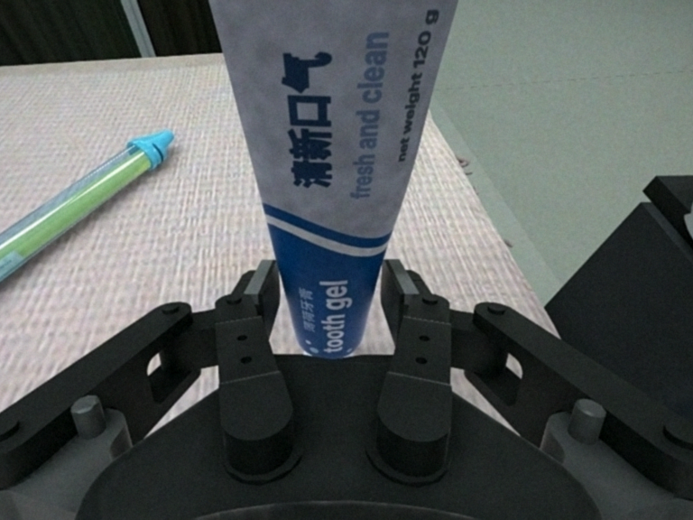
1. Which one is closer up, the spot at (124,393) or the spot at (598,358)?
Between the spot at (598,358) and the spot at (124,393), the nearer to the camera turns out to be the spot at (124,393).
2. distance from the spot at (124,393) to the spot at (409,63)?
The distance of the spot at (124,393) from the spot at (409,63) is about 0.104 metres.
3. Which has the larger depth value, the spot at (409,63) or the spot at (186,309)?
Between the spot at (409,63) and the spot at (186,309), the more distant from the lens is the spot at (186,309).
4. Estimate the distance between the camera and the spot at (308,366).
The depth of the spot at (308,366) is 0.083 metres.
